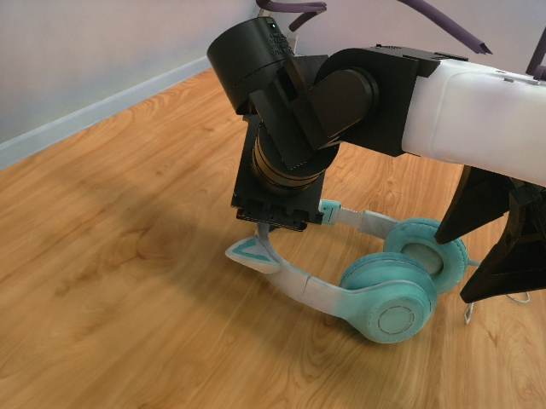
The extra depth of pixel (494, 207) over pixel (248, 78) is 16 centimetres.
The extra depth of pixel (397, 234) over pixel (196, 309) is 13 centimetres.
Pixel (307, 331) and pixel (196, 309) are 10 centimetres apart.
